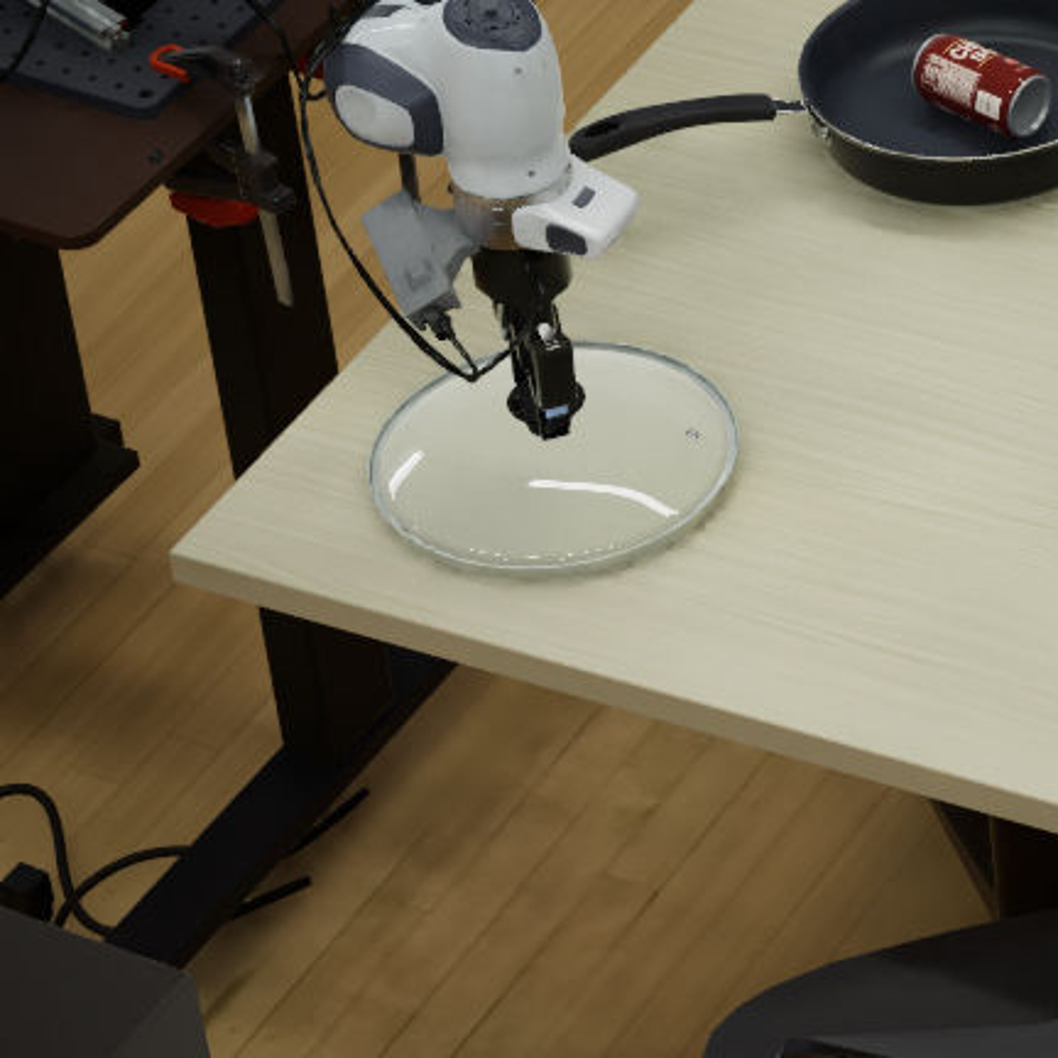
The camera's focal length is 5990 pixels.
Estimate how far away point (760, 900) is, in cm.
510.8
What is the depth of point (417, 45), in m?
4.201
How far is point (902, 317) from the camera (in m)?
4.558
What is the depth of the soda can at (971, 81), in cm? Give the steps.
Physical span ≈ 11.4 cm
Edge pixels: (916, 57), (1047, 114)
Span in the image = √((1047 - 916)² + (114 - 57)²) = 143 px
Distance from the camera = focal length × physical span / span in the image = 5990 × 11.4 / 143 = 477.5 cm
